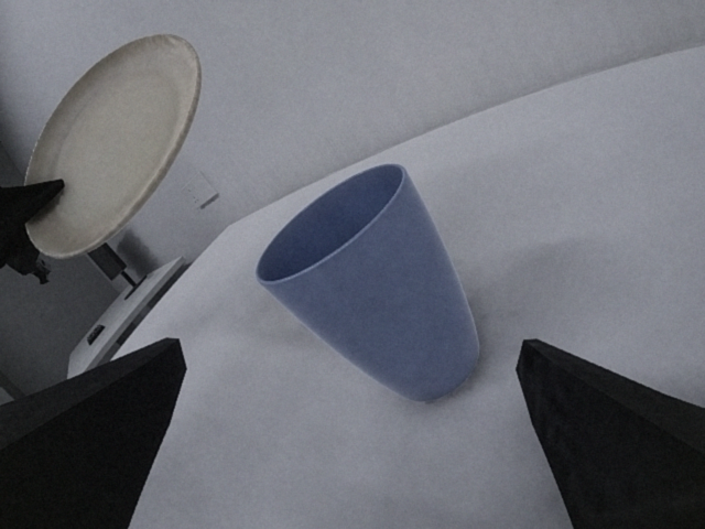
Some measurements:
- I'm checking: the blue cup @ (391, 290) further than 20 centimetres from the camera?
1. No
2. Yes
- 1.
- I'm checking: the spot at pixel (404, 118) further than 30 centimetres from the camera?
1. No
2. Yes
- 2.
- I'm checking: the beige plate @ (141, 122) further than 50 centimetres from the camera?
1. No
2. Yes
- 1.
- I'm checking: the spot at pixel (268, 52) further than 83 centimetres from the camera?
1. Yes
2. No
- 2.
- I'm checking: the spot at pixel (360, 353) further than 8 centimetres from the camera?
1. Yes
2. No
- 1.
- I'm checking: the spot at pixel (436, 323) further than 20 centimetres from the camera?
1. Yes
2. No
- 2.
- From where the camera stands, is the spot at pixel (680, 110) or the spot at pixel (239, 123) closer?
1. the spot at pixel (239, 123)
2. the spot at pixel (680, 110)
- 2.
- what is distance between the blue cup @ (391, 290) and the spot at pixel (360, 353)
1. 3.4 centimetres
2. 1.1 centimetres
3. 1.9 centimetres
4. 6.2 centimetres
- 1.
